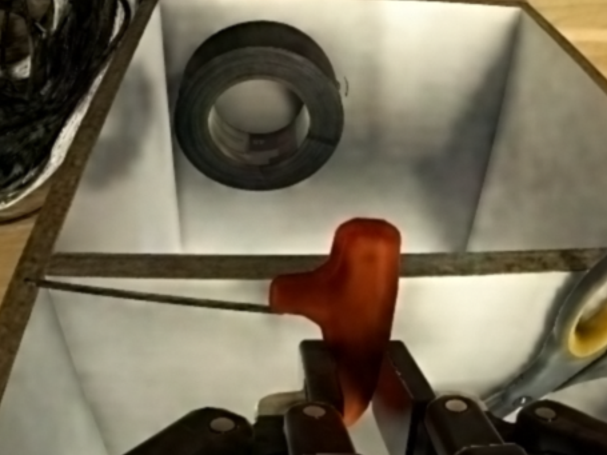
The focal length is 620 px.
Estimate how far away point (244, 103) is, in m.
0.507
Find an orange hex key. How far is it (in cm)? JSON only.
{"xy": [348, 304], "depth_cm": 14.7}
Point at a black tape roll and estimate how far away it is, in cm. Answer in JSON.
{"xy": [202, 78], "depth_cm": 43.6}
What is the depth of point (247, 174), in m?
0.487
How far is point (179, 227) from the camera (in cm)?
58.4
